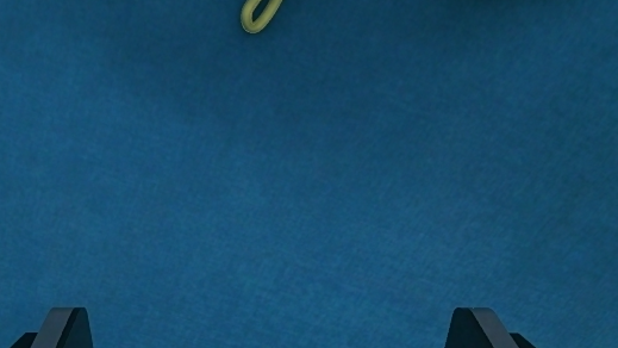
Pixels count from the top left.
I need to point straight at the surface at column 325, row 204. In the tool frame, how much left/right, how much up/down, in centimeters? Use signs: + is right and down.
3.0, 2.1

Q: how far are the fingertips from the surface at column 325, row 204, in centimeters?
9.5

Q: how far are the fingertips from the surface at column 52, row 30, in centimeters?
12.8

